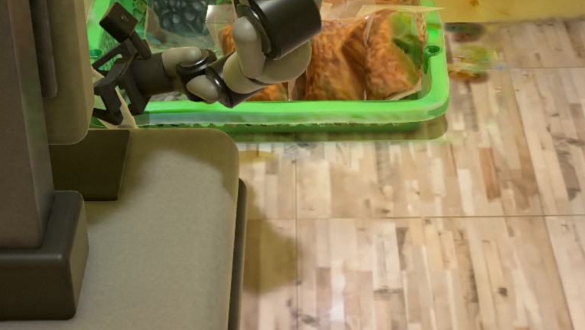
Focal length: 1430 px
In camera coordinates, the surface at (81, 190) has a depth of 1.71 m.
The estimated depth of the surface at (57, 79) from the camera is 1.53 m.
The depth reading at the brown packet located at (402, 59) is 2.14 m.
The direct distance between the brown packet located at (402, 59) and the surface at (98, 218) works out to 0.64 m.
